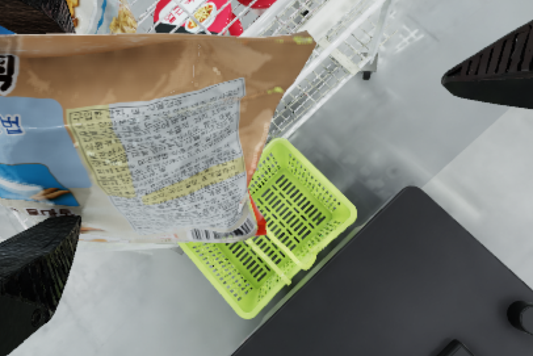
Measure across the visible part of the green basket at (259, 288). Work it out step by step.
Physical size: about 34.3 cm
Opposite edges: (212, 283), (320, 173)
Size in the image = sqrt((320 - 212)^2 + (283 - 173)^2) = 154 px
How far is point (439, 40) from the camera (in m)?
1.090
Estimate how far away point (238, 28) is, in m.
0.711
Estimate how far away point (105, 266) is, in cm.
114.1
